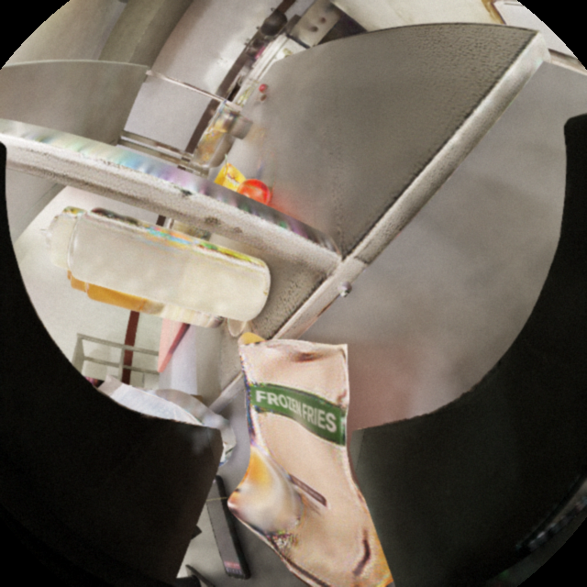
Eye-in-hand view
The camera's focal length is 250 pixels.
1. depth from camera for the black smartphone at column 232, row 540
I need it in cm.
21.1
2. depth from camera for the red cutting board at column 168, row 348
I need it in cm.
70.9
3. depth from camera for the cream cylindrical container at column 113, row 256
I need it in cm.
17.1
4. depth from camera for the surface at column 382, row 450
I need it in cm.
6.0
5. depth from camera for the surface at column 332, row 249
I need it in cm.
18.0
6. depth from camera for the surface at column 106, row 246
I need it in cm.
16.7
